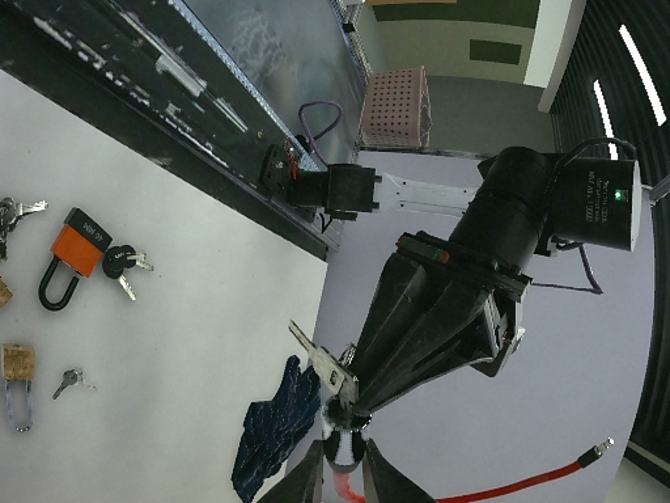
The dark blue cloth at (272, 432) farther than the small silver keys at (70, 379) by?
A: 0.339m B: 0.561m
A: 0.339m
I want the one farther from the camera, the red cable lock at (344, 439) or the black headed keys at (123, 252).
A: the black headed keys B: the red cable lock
A: the black headed keys
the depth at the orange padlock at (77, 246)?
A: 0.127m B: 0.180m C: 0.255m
B: 0.180m
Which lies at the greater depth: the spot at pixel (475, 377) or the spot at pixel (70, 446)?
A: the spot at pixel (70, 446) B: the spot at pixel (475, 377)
B: the spot at pixel (475, 377)
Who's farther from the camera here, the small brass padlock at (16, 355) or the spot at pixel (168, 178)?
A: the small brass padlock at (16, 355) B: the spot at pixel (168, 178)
B: the spot at pixel (168, 178)
